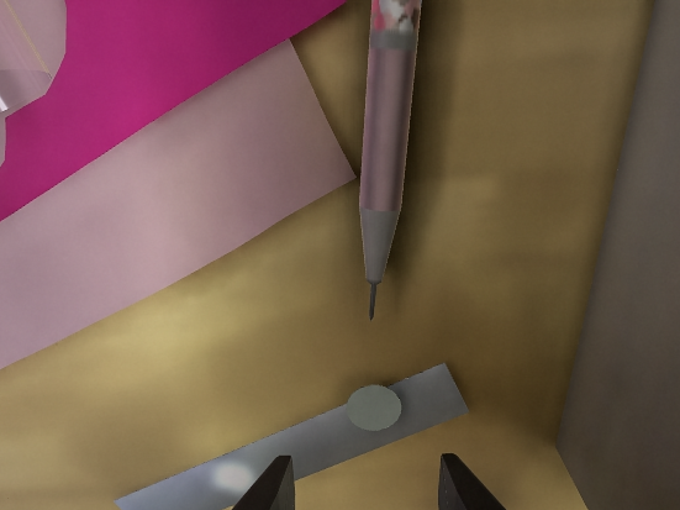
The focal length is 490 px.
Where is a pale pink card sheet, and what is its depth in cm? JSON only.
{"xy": [52, 289], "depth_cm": 12.8}
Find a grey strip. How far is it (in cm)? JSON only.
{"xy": [322, 441], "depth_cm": 14.9}
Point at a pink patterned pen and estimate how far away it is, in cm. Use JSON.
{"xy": [391, 57], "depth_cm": 9.8}
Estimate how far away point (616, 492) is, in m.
0.12
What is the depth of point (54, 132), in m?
0.11
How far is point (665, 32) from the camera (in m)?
0.10
